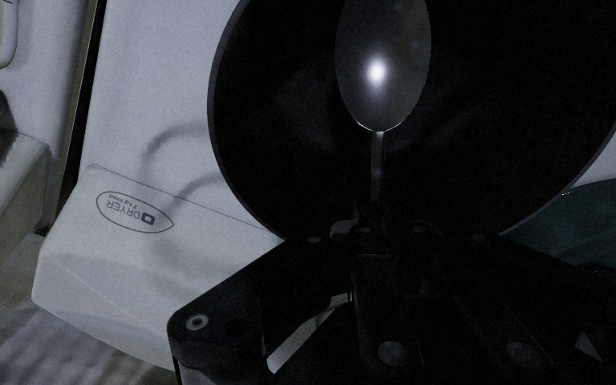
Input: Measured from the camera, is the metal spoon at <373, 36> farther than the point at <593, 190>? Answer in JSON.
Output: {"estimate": false}
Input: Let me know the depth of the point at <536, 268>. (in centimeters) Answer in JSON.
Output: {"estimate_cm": 10.2}
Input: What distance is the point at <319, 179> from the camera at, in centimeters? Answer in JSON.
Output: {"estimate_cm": 26.8}
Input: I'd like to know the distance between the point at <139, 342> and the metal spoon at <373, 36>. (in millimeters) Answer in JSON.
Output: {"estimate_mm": 319}
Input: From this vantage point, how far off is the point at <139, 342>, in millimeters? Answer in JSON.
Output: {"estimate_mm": 317}
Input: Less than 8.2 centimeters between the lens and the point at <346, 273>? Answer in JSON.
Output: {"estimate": false}
